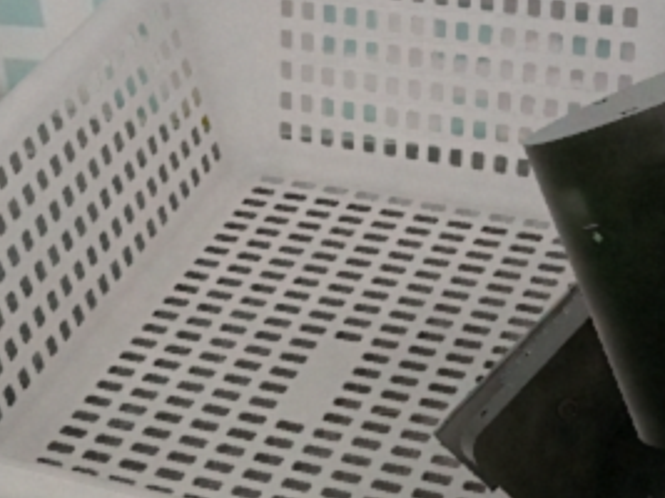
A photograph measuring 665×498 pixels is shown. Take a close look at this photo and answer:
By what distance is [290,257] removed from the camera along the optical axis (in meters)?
0.750

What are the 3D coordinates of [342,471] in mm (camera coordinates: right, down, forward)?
(4, 84, 648)

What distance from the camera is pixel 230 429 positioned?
2.208 ft

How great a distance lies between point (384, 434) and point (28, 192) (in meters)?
0.258

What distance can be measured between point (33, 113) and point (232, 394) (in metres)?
0.136

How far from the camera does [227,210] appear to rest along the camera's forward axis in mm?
784

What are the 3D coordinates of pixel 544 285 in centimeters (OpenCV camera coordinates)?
(8.9, 1.5, 73.0)

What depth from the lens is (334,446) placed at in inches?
25.50

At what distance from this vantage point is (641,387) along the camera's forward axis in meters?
0.301

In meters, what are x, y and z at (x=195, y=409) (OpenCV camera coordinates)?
(-0.053, 0.062, 0.673)

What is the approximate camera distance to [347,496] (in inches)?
25.06

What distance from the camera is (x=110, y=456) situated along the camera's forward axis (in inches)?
26.24

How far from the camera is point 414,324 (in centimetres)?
70.3

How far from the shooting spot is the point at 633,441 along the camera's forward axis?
37.9cm
